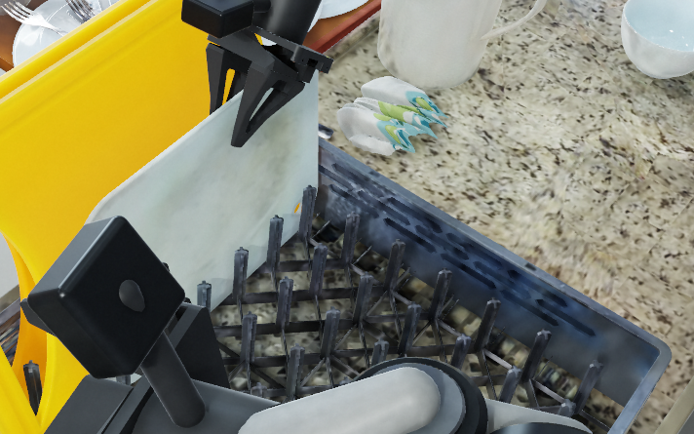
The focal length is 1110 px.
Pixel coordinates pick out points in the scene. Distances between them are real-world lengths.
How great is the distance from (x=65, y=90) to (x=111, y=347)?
55.0cm

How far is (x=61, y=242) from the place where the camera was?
91.2 cm

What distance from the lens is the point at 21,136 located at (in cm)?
85.7

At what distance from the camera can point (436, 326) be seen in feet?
3.60

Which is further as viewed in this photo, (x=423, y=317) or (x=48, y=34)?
(x=48, y=34)

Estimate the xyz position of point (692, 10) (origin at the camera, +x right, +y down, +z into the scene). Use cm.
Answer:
(44.2, -26.5, 143.6)

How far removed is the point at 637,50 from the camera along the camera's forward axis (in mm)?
1380

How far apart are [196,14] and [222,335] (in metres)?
0.36

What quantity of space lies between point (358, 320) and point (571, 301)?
0.20m

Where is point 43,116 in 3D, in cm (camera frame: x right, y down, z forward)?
(-24.0, -7.9, 86.9)

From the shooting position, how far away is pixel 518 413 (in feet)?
1.39

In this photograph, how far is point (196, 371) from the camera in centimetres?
46.3

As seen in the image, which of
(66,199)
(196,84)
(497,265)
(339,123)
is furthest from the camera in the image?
(339,123)

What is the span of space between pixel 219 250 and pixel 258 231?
0.06m

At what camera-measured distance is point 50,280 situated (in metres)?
0.37

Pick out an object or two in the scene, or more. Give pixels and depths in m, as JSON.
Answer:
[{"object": "grey dish rack", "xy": [367, 207], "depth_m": 1.151}, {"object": "patterned cloth", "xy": [409, 115], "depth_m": 1.263}, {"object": "pitcher", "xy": [420, 19], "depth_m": 1.276}, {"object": "yellow cutting board", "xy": [54, 50], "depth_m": 0.877}, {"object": "pale blue bowl", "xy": [680, 34], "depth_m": 1.453}]

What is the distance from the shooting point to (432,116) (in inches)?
50.71

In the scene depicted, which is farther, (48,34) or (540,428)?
(48,34)
